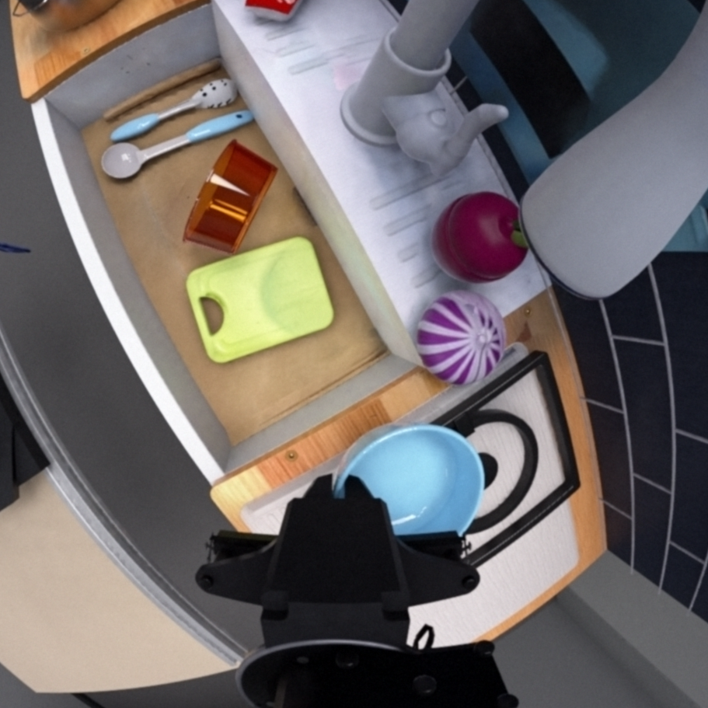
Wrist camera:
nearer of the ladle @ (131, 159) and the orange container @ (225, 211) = The orange container.
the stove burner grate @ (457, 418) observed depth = 8.8 inches.
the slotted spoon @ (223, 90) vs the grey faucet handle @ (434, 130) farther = The slotted spoon.
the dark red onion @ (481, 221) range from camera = 6.6 inches.
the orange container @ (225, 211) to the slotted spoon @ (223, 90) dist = 6.5 inches.
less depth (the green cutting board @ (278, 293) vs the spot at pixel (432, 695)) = The spot at pixel (432, 695).
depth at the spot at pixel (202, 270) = 10.4 inches.
